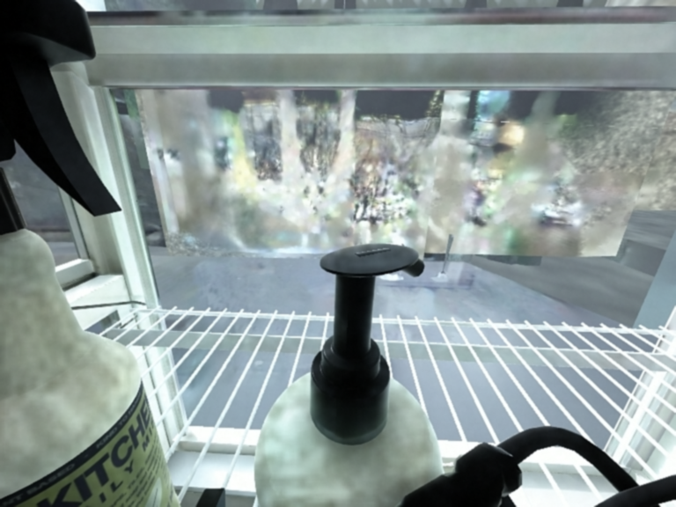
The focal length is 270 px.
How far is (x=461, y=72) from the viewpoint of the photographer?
0.986ft

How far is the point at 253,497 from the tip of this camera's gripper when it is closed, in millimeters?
123

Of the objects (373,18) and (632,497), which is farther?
(373,18)

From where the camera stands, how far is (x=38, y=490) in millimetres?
86

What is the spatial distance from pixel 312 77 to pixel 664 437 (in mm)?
781

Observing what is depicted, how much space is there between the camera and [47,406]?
0.089m

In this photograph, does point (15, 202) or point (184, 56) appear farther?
point (184, 56)

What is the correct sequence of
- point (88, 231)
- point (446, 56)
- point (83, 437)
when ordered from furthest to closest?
point (88, 231), point (446, 56), point (83, 437)

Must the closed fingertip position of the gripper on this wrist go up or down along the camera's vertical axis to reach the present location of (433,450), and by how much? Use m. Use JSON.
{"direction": "up", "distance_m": 0.023}

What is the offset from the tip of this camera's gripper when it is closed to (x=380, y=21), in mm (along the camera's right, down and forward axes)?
(38, -327, 170)

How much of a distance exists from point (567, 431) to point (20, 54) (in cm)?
18.4

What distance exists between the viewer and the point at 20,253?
0.085 metres

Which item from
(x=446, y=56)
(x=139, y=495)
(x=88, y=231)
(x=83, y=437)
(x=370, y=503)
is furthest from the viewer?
(x=88, y=231)

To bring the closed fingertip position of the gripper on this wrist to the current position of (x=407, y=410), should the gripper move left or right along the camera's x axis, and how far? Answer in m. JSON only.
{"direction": "right", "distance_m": 0.019}

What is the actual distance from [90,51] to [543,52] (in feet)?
1.320

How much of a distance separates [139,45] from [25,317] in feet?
1.168

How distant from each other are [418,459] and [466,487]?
0.66 inches

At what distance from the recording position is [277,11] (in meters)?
0.278

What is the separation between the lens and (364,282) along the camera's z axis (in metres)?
0.071

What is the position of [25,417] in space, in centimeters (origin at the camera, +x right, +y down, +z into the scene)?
(-10.0, 5.2, 8.5)

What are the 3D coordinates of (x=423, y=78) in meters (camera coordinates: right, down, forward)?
(0.098, -0.200, 0.304)

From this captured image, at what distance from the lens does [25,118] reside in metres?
0.066

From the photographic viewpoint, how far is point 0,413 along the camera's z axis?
3.24 inches

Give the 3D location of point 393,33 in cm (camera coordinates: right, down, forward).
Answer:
(5.9, -23.1, 27.9)

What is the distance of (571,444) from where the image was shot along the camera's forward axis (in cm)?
8.3
